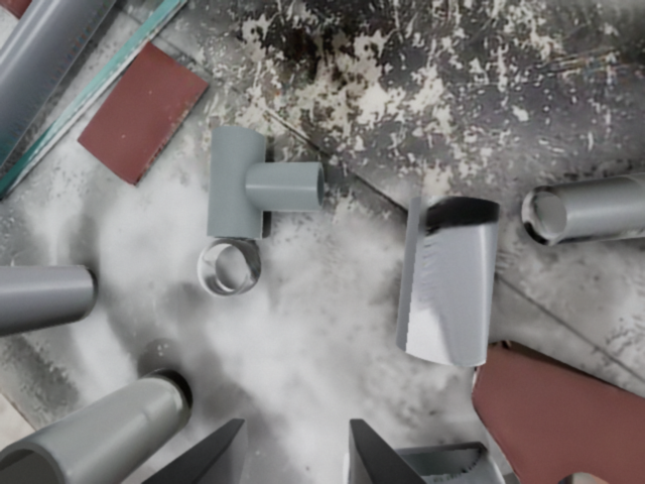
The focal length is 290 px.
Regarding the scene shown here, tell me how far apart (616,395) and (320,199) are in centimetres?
14.4

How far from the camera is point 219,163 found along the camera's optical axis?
4.99 inches

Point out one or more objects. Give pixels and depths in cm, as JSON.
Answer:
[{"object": "teal green strip", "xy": [15, 172], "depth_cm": 17.8}, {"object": "reddish-brown rectangular sheet", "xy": [136, 126], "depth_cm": 16.2}]

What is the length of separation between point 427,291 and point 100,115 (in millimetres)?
197

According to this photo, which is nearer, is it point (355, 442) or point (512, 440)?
point (355, 442)

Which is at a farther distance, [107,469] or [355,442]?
[107,469]

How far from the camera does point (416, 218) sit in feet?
0.357

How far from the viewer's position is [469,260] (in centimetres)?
9.8

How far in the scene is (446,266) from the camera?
0.325 feet

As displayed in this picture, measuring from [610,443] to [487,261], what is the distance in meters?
0.093

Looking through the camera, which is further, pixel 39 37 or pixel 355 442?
pixel 39 37

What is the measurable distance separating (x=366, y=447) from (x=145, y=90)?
7.66 inches

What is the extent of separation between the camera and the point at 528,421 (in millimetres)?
121

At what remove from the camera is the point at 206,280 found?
141 mm

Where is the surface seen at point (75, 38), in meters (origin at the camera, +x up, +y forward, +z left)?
(0.112, 0.162, 0.137)

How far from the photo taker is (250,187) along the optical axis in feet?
0.412

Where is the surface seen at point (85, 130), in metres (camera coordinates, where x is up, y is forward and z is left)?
(0.064, 0.168, 0.137)

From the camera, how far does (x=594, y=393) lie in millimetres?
117
